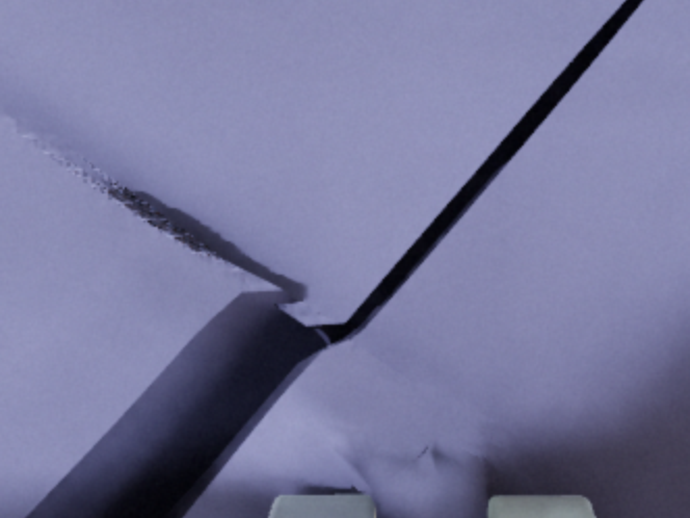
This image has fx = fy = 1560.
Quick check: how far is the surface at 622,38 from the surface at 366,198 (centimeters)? Roughly 2.7 cm.
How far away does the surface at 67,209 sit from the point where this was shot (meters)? Roughly 0.126 m.
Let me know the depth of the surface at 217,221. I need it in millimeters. Roughly 129 mm.
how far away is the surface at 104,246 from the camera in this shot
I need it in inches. Roughly 4.7 in.
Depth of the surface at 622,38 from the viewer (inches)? Roughly 5.2 in.
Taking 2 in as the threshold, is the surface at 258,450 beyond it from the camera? Yep.
